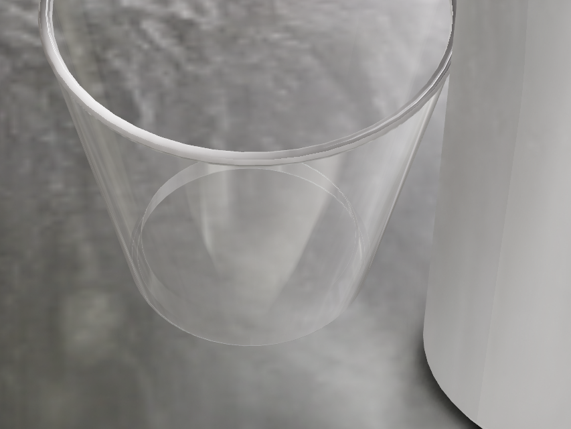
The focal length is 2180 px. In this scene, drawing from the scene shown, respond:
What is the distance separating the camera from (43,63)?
569 mm

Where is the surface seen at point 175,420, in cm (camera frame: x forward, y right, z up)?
(49.3, -2.5, -4.7)

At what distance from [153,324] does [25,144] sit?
0.07 m

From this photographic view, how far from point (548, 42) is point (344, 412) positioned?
13.2 cm

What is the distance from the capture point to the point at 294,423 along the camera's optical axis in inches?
19.43

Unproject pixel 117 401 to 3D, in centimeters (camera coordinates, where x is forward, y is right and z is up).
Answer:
(49.7, -3.8, -4.2)

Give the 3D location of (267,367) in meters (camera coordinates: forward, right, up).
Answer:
(0.504, -0.004, -0.035)

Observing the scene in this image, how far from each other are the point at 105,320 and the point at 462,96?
12.3 cm

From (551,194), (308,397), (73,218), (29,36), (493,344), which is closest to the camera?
(551,194)

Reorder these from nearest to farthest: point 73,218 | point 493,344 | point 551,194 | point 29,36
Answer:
point 551,194 → point 493,344 → point 73,218 → point 29,36

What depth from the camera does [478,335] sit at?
1.531ft

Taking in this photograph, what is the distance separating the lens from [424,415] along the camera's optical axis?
49.5 centimetres

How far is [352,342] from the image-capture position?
0.51 meters

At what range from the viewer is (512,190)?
1.406 feet

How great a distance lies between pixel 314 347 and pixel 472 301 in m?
0.06

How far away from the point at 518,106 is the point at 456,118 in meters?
0.03

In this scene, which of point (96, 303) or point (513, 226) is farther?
point (96, 303)

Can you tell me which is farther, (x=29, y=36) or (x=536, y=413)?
(x=29, y=36)

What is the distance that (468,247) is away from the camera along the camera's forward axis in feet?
1.48

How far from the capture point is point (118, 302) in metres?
0.52

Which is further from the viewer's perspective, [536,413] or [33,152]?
[33,152]

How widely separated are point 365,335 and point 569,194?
0.10 meters

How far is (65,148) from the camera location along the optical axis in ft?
1.80
